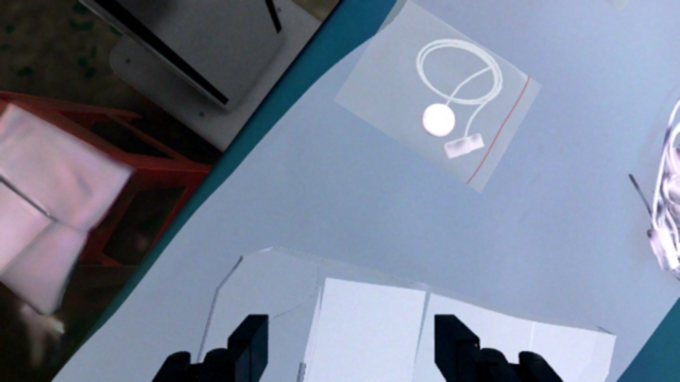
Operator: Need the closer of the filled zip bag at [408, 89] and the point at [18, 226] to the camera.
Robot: filled zip bag at [408, 89]
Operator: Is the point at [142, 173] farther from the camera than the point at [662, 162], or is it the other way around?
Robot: point at [142, 173]
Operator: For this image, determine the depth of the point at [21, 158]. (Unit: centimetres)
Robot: 57
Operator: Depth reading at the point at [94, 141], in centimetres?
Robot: 62
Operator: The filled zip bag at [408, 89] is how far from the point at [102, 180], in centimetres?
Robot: 60
